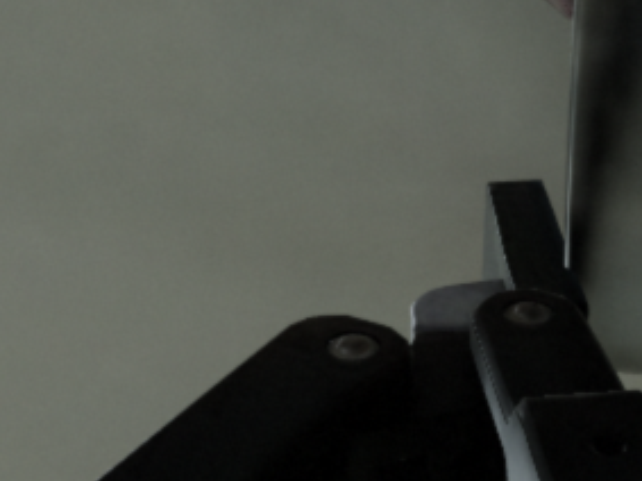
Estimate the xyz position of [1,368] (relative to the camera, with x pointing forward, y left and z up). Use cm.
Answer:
(27.5, 7.0, -2.8)

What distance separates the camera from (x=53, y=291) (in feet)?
0.830

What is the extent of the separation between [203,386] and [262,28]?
0.099m

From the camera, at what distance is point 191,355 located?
262 mm

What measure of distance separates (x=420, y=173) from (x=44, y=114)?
6.7cm

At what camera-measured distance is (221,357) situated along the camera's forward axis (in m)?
0.261

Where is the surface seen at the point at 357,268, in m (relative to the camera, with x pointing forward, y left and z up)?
(0.236, -0.007, -0.005)

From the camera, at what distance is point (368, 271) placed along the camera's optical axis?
0.236m

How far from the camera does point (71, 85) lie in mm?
212

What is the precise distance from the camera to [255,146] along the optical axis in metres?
0.216

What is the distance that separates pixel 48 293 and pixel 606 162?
15.5cm

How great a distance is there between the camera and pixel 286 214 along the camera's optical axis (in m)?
0.227

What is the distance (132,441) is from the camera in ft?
0.948

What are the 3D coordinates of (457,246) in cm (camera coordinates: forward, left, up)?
(22.8, -2.5, -0.1)

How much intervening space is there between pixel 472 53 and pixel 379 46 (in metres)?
0.015

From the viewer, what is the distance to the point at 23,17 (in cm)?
20.2
